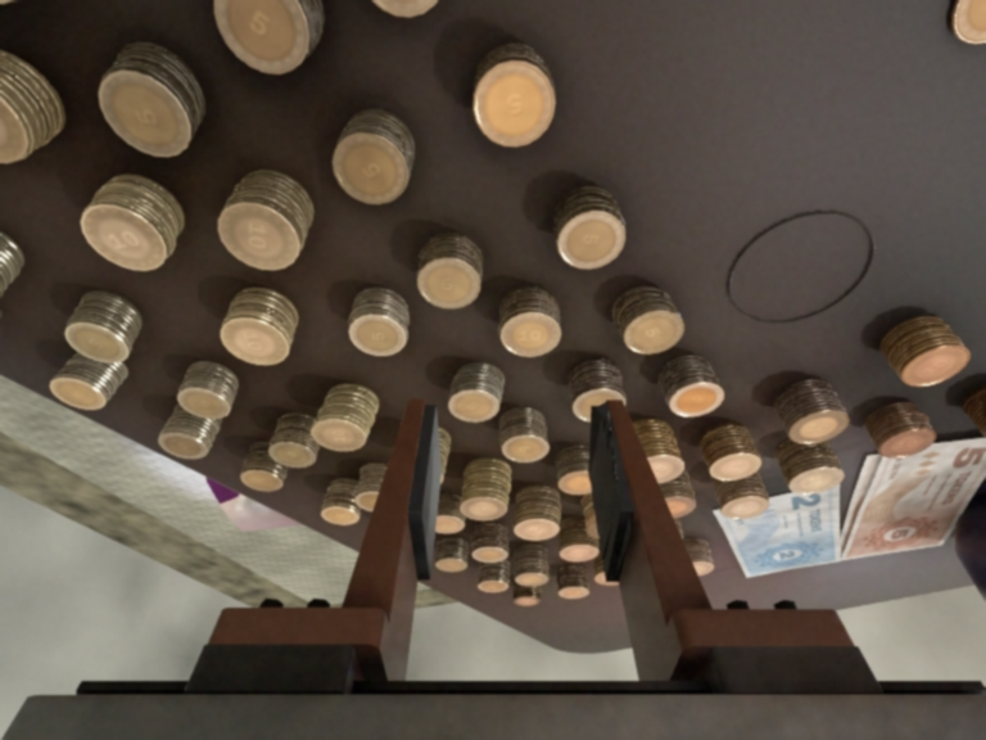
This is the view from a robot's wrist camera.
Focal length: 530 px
**how far forward along the tool axis is the stacked coin at 498,104 relative to the finger tips**
Estimated 0.067 m.

**In this wrist-cam shot, is the spot at 438,246 on the left or the right side of the fingers?**
Left, I think.

**Tell the distance of the fingers tips to the brown note at 921,501.**
0.355 m.

**The spot at 539,504 or the spot at 869,527: which one is nearer the fingertips?**
The nearer one: the spot at 539,504.

**Tell me the sideways offset of the stacked coin at 498,104 relative to the end effector.**
Maybe 0.004 m to the left.

